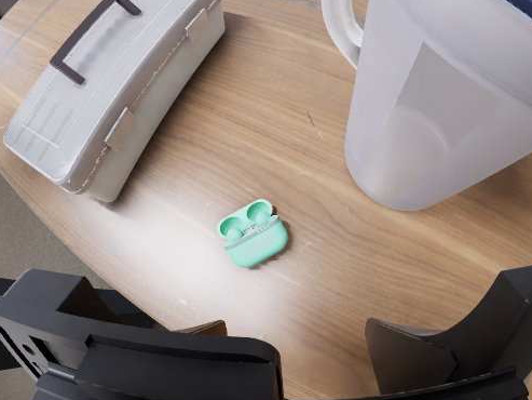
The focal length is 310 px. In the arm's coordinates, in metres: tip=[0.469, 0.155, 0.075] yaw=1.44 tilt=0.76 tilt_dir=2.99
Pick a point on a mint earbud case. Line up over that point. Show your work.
Mint earbud case: at (253, 242)
Going straight down, the gripper lands at: (293, 309)
Error right in the picture ≈ -0.037 m
Error up in the picture ≈ 0.064 m
Picture right, in the arm's axes = (cos(yaw), sin(yaw)) = (cos(1.44), sin(1.44)) = (0.130, 0.991)
Picture up, in the arm's axes = (-sin(yaw), cos(yaw)) = (-0.991, 0.130)
Move = error right × picture right + error up × picture up = -0.037 × (0.130, 0.991) + 0.064 × (-0.991, 0.130) = (-0.068, -0.028) m
New position = tip + move = (0.469, 0.155) + (-0.068, -0.028) = (0.401, 0.127) m
Distance to move = √((-0.068)² + (-0.028)²) = 0.074 m
Lined up before moving (within 0.02 m)? 0.074 ≥ 0.02, so no
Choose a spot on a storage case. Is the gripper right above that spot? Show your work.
Storage case: at (136, 65)
Going straight down, the gripper lands at: (293, 309)
Error right in the picture ≈ -0.150 m
Error up in the picture ≈ 0.220 m
Picture right, in the arm's axes = (cos(yaw), sin(yaw)) = (cos(1.44), sin(1.44)) = (0.130, 0.991)
Picture up, in the arm's axes = (-sin(yaw), cos(yaw)) = (-0.991, 0.130)
Move = error right × picture right + error up × picture up = -0.150 × (0.130, 0.991) + 0.220 × (-0.991, 0.130) = (-0.238, -0.120) m
New position = tip + move = (0.469, 0.155) + (-0.238, -0.120) = (0.231, 0.035) m
Distance to move = √((-0.238)² + (-0.120)²) = 0.267 m
Lined up (within 0.02 m)? 0.267 ≥ 0.02, so no
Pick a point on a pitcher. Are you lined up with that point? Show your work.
Pitcher: at (409, 128)
Going straight down, the gripper lands at: (293, 309)
Error right in the picture ≈ 0.070 m
Error up in the picture ≈ 0.110 m
Picture right, in the arm's axes = (cos(yaw), sin(yaw)) = (cos(1.44), sin(1.44)) = (0.130, 0.991)
Picture up, in the arm's axes = (-sin(yaw), cos(yaw)) = (-0.991, 0.130)
Move = error right × picture right + error up × picture up = 0.070 × (0.130, 0.991) + 0.110 × (-0.991, 0.130) = (-0.100, 0.084) m
New position = tip + move = (0.469, 0.155) + (-0.100, 0.084) = (0.369, 0.239) m
Distance to move = √((-0.100)² + 0.084²) = 0.131 m
Lined up (within 0.02 m)? 0.131 ≥ 0.02, so no
